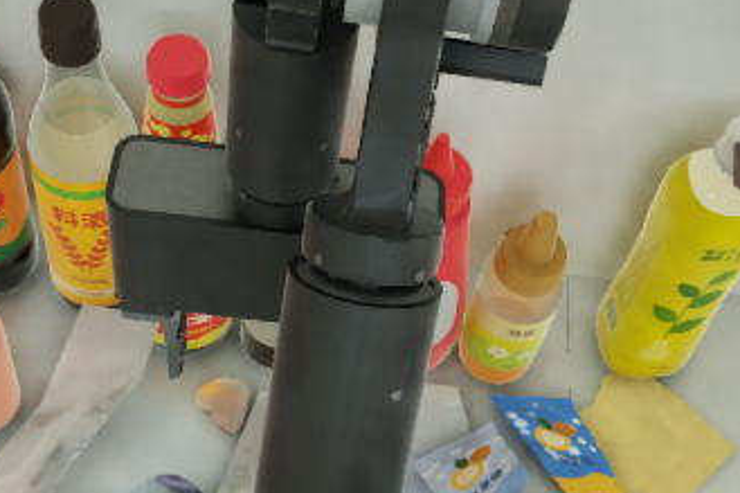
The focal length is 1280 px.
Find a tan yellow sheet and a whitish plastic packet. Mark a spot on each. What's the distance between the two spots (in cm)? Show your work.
Tan yellow sheet: pixel (689, 449), depth ≈ 78.2 cm
Whitish plastic packet: pixel (91, 354), depth ≈ 73.9 cm
Offset in the image plane ≈ 36.3 cm
Depth offset = 78.2 − 73.9 = 4.3 cm
Total distance = √(offset in the image plane² + depth offset²) = √(36.3² + 4.3²) = 36.6 cm
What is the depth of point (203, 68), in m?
0.60
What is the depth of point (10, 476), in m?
0.71
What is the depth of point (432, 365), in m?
0.79
